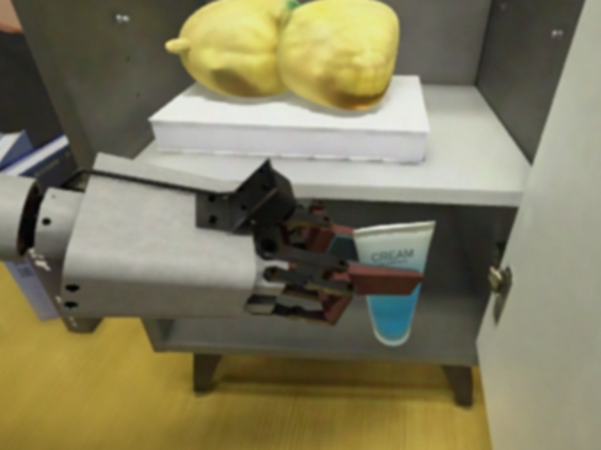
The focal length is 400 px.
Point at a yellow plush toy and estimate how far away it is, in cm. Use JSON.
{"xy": [344, 67], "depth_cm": 33.5}
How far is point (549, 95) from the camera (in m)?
0.346
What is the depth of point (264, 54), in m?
0.360
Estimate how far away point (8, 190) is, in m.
0.176
